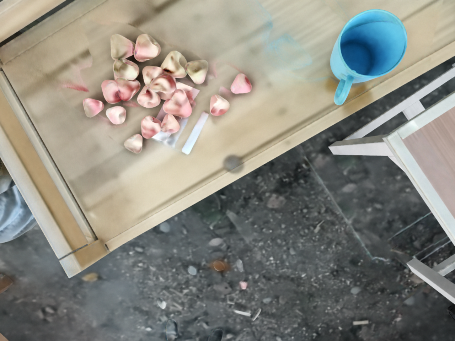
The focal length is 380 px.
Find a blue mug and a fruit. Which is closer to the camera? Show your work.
Blue mug: pixel (385, 34), depth ≈ 55.1 cm
Fruit: pixel (130, 145), depth ≈ 61.9 cm
Comparison: 55.1 < 61.9
Closer: blue mug
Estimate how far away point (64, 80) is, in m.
0.652
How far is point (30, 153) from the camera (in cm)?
59.1
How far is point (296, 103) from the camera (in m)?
0.627
